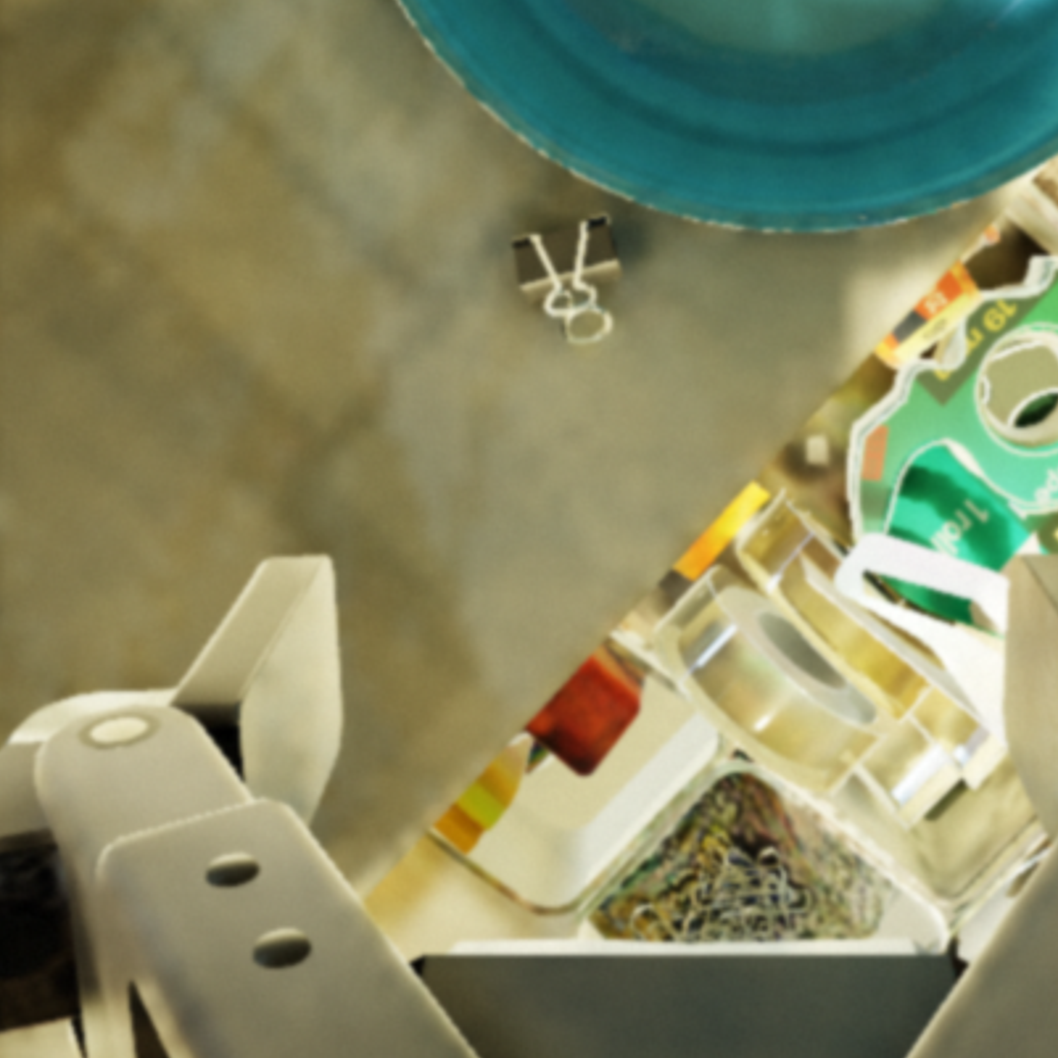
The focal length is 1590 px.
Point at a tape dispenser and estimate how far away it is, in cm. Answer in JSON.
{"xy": [837, 621], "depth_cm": 39.4}
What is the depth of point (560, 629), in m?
0.25
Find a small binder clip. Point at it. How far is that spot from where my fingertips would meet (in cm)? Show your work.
Where the fingertips would meet: at (678, 616), depth ≈ 17.2 cm
Small binder clip: at (560, 254), depth ≈ 23.9 cm
Ahead = object depth - fingertip depth = 23.9 - 17.2 = 6.7 cm
Right of the fingertips ≈ -1.7 cm
Down from the fingertips ≈ -4.7 cm
Straight-line distance = sqrt(ahead^2 + right^2 + down^2) = sqrt(6.7^2 + (-1.7)^2 + (-4.7)^2) = 8.4 cm
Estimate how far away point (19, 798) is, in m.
0.12
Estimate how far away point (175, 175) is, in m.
0.24
